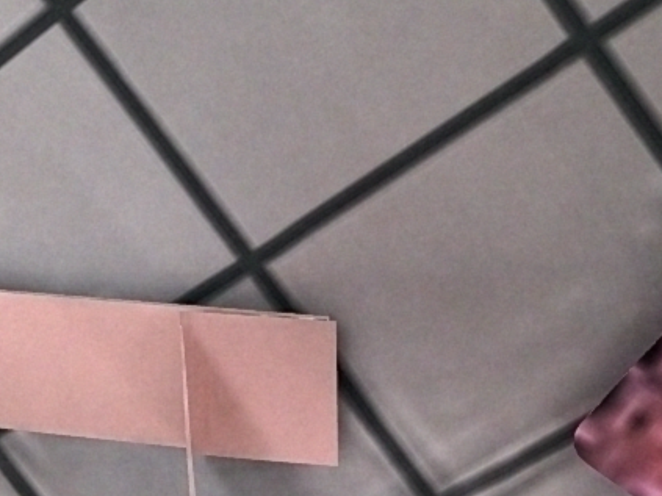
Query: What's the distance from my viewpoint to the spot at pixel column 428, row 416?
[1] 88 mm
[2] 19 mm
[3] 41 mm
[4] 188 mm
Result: [4] 188 mm
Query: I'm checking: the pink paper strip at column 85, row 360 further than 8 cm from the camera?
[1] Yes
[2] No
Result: [1] Yes
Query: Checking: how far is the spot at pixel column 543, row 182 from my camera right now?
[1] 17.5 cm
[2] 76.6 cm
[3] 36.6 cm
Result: [1] 17.5 cm
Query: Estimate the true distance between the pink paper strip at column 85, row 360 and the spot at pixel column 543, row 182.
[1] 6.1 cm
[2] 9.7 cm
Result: [1] 6.1 cm
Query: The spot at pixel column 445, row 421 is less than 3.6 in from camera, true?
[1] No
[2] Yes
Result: [1] No
